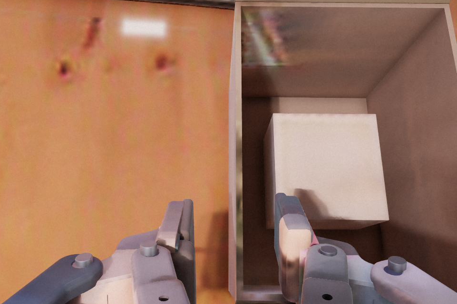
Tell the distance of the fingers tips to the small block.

About 8 centimeters from the small block.

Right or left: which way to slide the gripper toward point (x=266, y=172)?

Right, I think.

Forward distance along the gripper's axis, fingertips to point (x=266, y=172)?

Roughly 11 centimeters.

